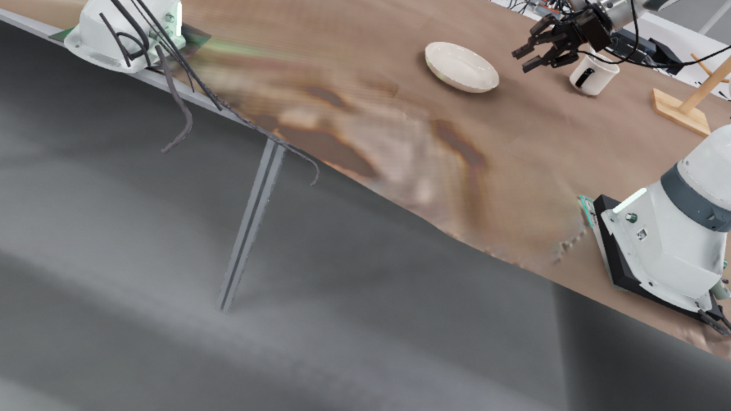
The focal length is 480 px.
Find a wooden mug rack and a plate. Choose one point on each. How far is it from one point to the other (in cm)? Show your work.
Wooden mug rack: pixel (678, 109), depth ≈ 142.0 cm
Plate: pixel (465, 71), depth ≈ 121.5 cm
Difference across the image ≈ 69.7 cm
Depth difference = 142.0 − 121.5 = 20.5 cm
Total distance = √(difference across the image² + depth difference²) = √(69.7² + 20.5²) = 72.7 cm
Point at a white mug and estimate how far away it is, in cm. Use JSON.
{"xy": [583, 79], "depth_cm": 129.6}
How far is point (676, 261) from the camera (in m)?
0.77
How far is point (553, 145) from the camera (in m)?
1.09
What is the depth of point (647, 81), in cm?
156.2
